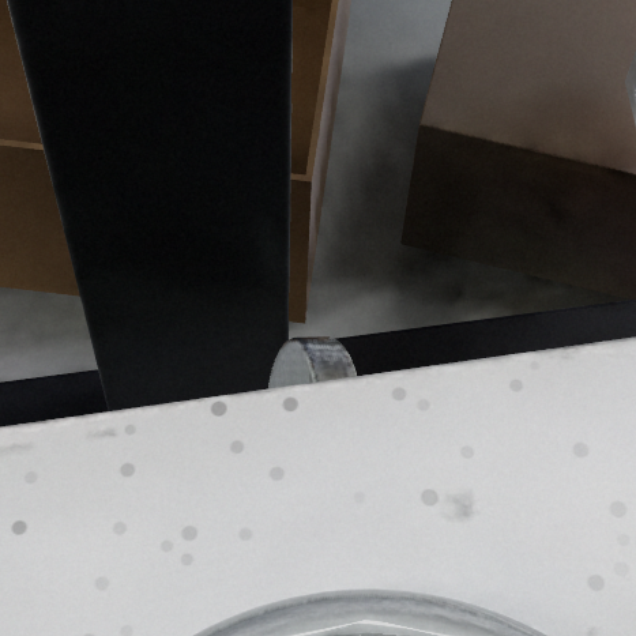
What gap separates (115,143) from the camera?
57.0cm

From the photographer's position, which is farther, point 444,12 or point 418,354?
point 444,12

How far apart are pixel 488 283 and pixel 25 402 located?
0.29 m

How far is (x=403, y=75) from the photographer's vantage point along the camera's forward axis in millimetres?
1045

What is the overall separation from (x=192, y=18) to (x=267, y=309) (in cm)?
21.8

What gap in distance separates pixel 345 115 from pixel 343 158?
32 millimetres

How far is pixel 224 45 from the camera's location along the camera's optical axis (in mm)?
527

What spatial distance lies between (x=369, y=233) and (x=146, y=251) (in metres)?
0.36

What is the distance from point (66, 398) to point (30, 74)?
1.172 feet

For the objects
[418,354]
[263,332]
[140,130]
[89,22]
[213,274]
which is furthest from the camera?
[418,354]

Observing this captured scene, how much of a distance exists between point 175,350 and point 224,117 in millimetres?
190

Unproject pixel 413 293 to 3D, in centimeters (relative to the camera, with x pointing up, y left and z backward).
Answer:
(1.5, -5.8, -97.8)

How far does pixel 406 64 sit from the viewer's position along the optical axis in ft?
3.44

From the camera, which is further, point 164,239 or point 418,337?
point 418,337

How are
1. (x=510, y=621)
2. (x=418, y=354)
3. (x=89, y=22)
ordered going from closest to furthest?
(x=510, y=621), (x=89, y=22), (x=418, y=354)

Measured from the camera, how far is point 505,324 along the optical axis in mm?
883

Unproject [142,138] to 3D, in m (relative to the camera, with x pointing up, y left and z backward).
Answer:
(0.064, 0.062, -0.570)

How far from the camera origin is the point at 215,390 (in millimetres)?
779

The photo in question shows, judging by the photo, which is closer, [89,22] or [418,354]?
[89,22]

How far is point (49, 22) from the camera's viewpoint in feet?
1.65

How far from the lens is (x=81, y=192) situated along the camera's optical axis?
0.60 metres

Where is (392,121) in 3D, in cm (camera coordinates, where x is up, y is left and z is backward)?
(12.5, -4.8, -103.0)

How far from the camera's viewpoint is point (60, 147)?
567 mm
